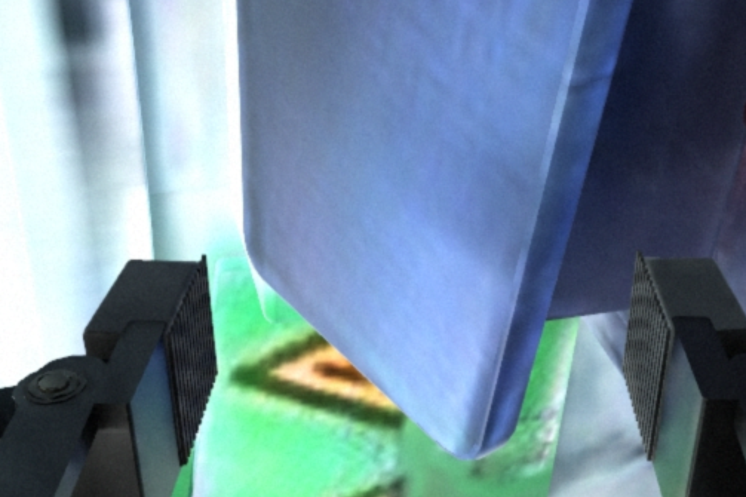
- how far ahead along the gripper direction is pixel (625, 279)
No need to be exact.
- approx. 5 centimeters
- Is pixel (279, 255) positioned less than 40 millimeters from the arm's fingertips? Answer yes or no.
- no
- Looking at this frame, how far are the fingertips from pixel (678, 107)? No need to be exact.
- approx. 6 centimeters
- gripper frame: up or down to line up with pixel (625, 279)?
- down
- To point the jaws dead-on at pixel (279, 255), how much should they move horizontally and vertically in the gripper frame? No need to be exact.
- 3 centimeters to the left / 3 centimeters down
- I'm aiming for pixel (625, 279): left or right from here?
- right
